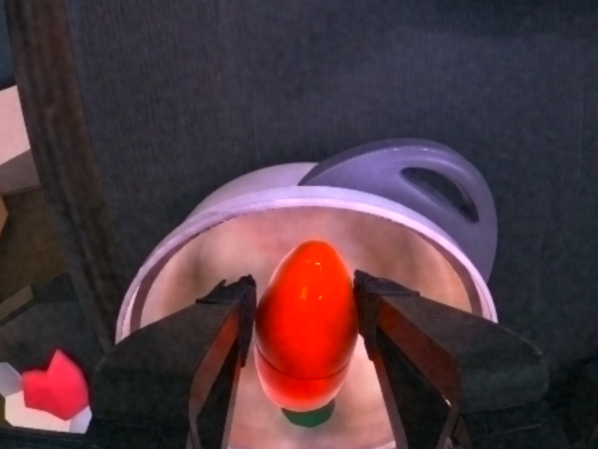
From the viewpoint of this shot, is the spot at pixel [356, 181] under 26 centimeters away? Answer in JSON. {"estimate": true}
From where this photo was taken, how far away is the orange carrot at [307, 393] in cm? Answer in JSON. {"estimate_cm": 13.8}
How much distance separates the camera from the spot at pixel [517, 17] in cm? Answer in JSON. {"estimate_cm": 13.2}
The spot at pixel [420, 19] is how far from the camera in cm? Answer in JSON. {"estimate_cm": 13.4}
